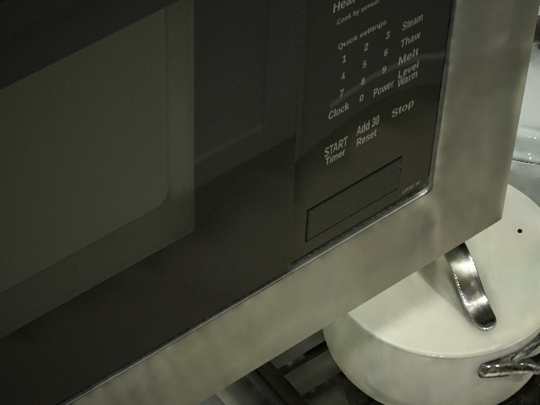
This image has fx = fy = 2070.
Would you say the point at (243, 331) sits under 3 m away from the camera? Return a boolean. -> True
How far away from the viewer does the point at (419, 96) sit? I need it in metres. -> 1.14
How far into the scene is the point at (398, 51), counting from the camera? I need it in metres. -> 1.10
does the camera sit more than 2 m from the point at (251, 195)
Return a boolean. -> False
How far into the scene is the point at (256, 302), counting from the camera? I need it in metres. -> 1.17
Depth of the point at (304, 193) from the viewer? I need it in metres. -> 1.13
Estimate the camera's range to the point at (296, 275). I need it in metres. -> 1.18
